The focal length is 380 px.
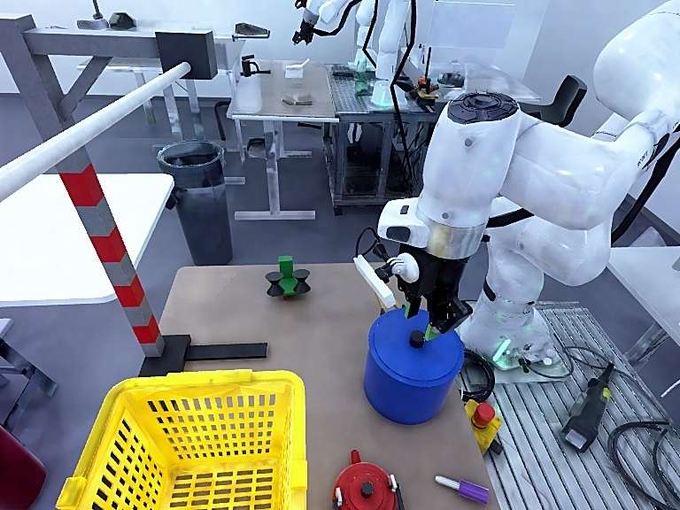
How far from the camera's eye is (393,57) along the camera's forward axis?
2.14 meters

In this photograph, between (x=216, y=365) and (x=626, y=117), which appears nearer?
(x=626, y=117)

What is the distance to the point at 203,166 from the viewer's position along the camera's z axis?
5.900ft

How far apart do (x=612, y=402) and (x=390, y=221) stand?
2.517 ft

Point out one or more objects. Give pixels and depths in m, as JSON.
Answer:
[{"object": "grey bin", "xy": [205, 172], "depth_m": 1.832}, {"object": "blue saucepan", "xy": [387, 397], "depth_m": 0.640}, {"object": "yellow shopping basket", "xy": [281, 382], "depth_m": 0.518}]

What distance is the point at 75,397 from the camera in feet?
5.22

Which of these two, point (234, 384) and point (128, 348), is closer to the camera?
point (234, 384)

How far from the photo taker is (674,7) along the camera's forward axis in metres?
0.48

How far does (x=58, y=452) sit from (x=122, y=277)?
130.4cm

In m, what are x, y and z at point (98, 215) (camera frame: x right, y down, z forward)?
(-0.331, -0.054, 0.520)

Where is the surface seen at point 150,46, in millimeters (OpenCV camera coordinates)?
(-198, -219, 398)

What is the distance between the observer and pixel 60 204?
43.15 inches

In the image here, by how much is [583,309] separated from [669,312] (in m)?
0.19

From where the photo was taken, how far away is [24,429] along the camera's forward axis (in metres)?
1.48

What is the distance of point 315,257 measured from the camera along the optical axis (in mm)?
2354

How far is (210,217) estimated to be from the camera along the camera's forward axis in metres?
2.00

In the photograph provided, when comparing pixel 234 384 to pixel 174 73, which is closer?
pixel 174 73

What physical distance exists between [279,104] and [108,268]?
1863 millimetres
